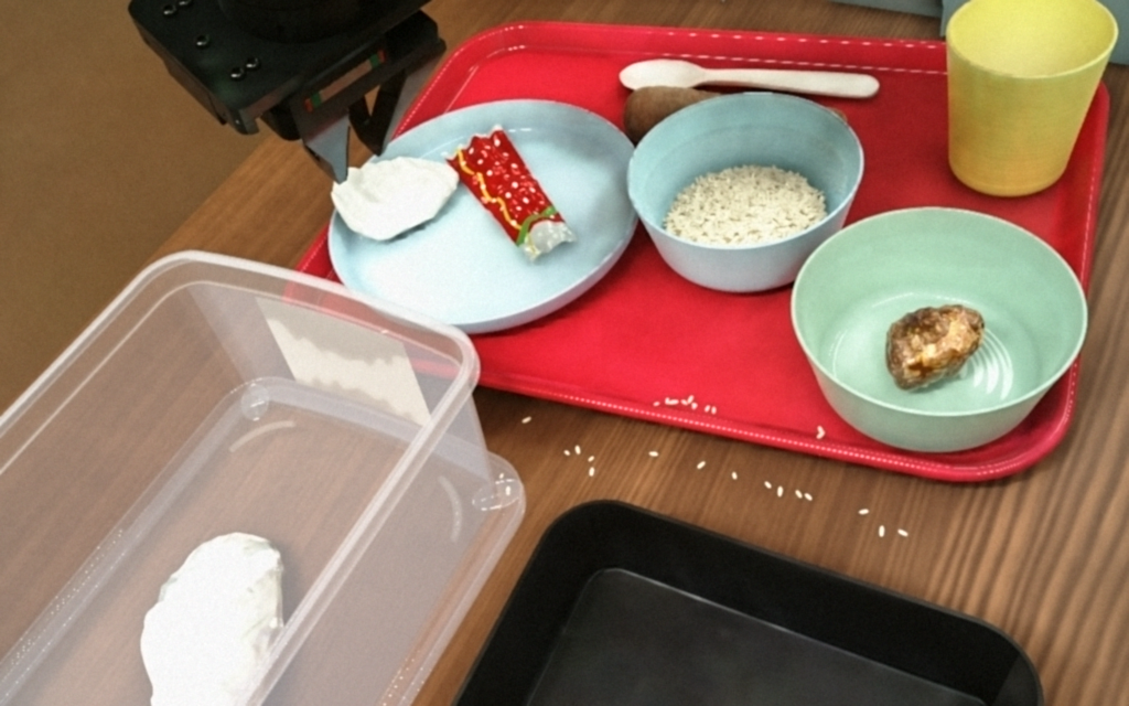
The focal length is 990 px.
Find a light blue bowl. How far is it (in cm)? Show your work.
Position in the image: (837, 159)
Edge pixels: (668, 264), (815, 103)
Span in the image = sqrt((815 - 668)^2 + (264 - 103)^2) = 218 px
Physical span: about 12.0 cm
Depth = focal length * physical span / span in the image = 990 * 12.0 / 218 = 54.5 cm
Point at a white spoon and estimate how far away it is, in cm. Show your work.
Position in the image: (806, 83)
Edge pixels: (620, 73), (878, 83)
Span in the image = sqrt((878 - 620)^2 + (83 - 73)^2) = 258 px
Physical span: about 16.1 cm
Depth = focal length * physical span / span in the image = 990 * 16.1 / 258 = 61.8 cm
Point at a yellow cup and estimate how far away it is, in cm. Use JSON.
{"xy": [1040, 49], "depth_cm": 51.1}
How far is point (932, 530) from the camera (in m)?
0.420
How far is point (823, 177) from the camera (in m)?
0.538
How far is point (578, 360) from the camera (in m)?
0.510
